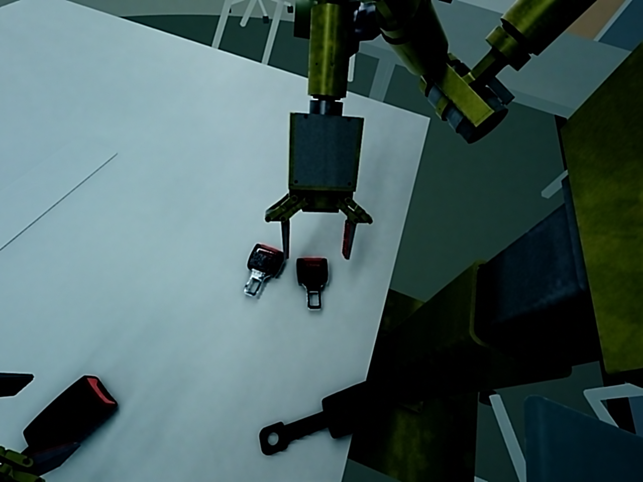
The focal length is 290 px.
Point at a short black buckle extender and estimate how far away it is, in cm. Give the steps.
Pixel: (311, 266)
Endpoints: (311, 257), (311, 309)
Apparent span = 309 - 257 = 52 px
Physical span ≈ 8.4 cm
Depth = focal length × physical span / apparent span = 290 × 8.4 / 52 = 46.8 cm
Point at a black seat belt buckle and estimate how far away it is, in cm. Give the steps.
Pixel: (341, 413)
Endpoints: (260, 444), (381, 398)
Apparent span = √((381 - 260)² + (444 - 398)²) = 129 px
Physical span ≈ 15.7 cm
Depth = focal length × physical span / apparent span = 290 × 15.7 / 129 = 35.3 cm
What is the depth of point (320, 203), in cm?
40.1
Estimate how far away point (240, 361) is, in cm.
40.4
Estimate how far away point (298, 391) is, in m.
0.393
